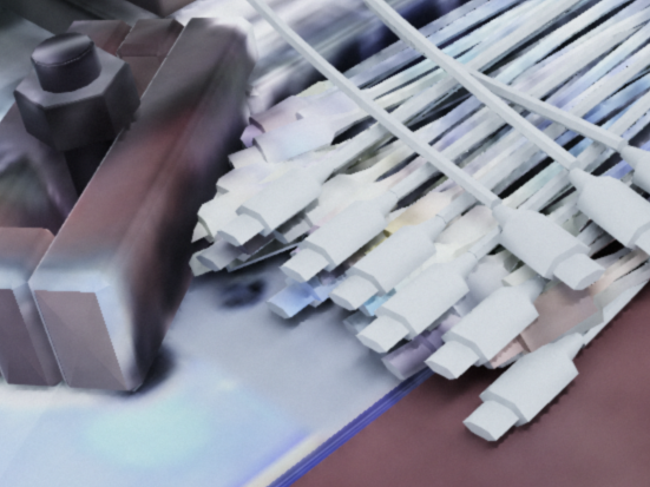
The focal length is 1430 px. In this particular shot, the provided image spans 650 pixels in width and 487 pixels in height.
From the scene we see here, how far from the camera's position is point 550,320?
0.235 meters

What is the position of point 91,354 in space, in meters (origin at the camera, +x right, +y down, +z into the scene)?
(-0.039, 0.019, 0.241)

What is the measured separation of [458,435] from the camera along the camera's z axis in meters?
0.229

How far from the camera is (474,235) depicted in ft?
0.829

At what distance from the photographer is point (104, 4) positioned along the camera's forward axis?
0.331m

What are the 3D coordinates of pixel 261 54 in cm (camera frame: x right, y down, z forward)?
(-1.3, -4.0, 30.0)

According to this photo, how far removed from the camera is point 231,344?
253 millimetres

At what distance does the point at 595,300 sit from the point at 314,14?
0.104 meters

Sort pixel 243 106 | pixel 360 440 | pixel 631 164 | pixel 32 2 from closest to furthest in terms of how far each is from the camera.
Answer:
pixel 360 440, pixel 631 164, pixel 243 106, pixel 32 2

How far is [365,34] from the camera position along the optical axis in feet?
0.997

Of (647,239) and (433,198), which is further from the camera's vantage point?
(433,198)

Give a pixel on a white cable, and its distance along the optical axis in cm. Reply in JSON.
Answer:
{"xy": [304, 188], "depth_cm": 25.9}

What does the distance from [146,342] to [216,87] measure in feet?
0.185

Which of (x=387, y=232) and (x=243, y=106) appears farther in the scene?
(x=243, y=106)

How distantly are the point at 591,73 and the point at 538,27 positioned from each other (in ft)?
0.062

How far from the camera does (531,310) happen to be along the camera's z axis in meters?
0.234

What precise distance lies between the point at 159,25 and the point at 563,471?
0.434ft

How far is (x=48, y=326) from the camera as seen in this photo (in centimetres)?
24.0

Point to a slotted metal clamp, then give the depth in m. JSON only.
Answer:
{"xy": [11, 265], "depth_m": 0.238}
